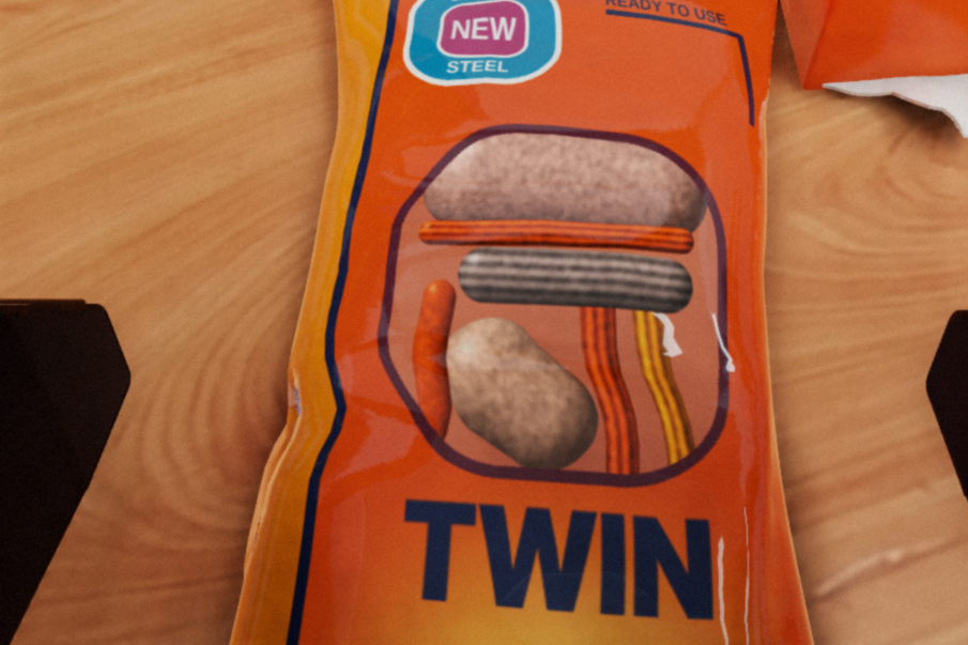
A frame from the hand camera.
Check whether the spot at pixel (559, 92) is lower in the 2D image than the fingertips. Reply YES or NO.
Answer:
NO.
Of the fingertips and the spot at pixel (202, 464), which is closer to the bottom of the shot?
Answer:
The spot at pixel (202, 464) is nearer the bottom of the shot than the fingertips.
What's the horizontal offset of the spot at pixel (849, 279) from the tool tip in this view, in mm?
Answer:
Best guess: 48 mm right.
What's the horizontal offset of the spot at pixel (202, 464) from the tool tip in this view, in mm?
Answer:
Best guess: 45 mm left.
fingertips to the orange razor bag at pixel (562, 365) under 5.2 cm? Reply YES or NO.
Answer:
YES
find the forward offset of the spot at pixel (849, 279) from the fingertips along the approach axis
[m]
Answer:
I'd say 0.040 m.
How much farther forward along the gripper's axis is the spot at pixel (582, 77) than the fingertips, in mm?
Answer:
About 49 mm along the axis.
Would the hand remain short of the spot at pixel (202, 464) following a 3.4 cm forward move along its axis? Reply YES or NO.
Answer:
NO
